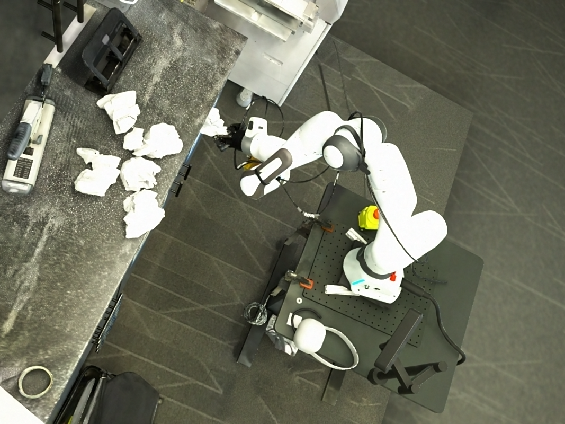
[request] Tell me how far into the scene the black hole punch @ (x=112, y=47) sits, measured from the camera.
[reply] Around 1.89 metres
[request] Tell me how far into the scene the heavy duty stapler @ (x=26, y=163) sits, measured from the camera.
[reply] Around 1.76 metres
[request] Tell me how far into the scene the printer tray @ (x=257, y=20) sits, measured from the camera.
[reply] Around 2.13 metres
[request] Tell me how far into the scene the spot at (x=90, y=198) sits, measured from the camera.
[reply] Around 1.81 metres
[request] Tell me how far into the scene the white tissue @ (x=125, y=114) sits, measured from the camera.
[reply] Around 1.85 metres
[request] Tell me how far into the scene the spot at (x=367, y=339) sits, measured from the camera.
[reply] Around 1.99 metres
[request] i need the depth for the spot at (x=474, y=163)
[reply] Around 3.39 metres
